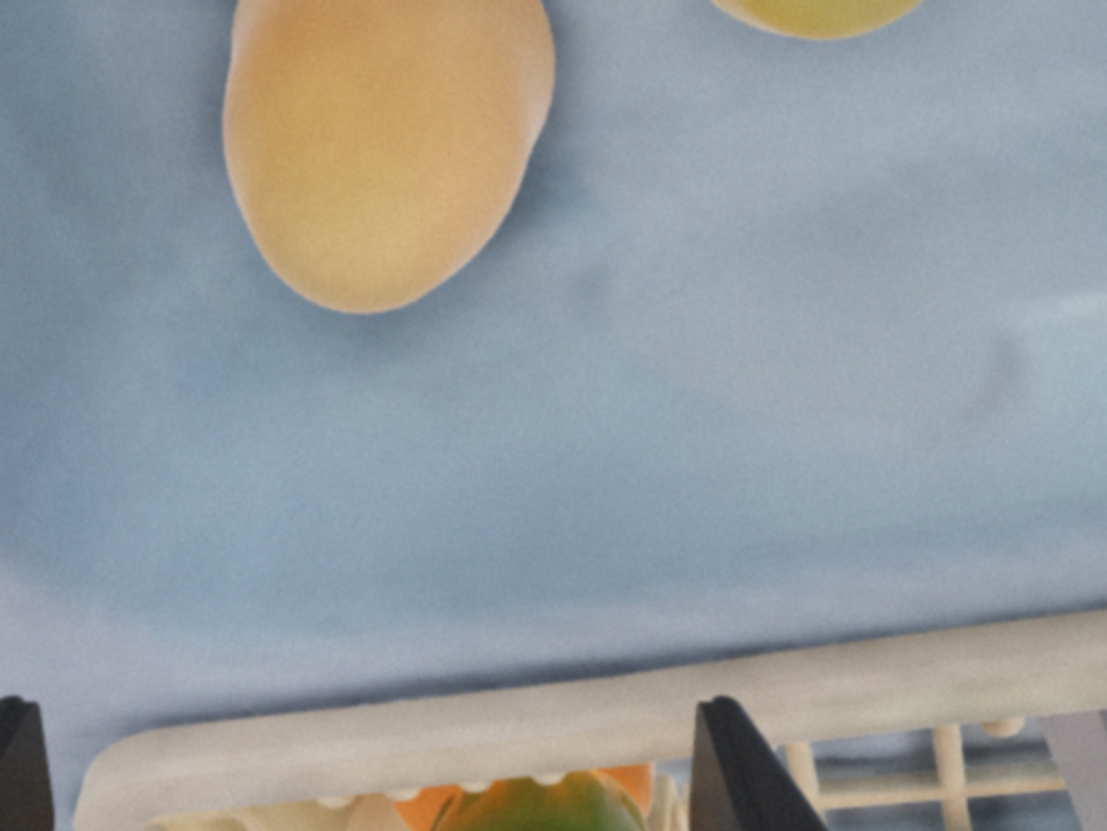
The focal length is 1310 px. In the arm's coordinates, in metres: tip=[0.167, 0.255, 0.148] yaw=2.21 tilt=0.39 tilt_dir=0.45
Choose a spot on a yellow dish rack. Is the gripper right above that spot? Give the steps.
Yellow dish rack: pixel (168, 805)
Spot straight below the gripper: (446, 259)
Gap right in the image ≈ -0.027 m
Gap up in the image ≈ -0.043 m
Image right, in the arm's axes = (cos(yaw), sin(yaw)) = (cos(2.21), sin(2.21)) = (-0.597, 0.803)
Image up, in the arm's axes = (-sin(yaw), cos(yaw)) = (-0.803, -0.597)
Move = gap right × image right + gap up × image up = -0.027 × (-0.597, 0.803) + (-0.043) × (-0.803, -0.597) = (0.051, 0.004) m
Target = tip + move = (0.167, 0.255) + (0.051, 0.004) = (0.218, 0.259) m
Length of the move = √(0.051² + 0.004²) = 0.051 m
Lined up (within 0.02 m)? 0.051 ≥ 0.02, so no
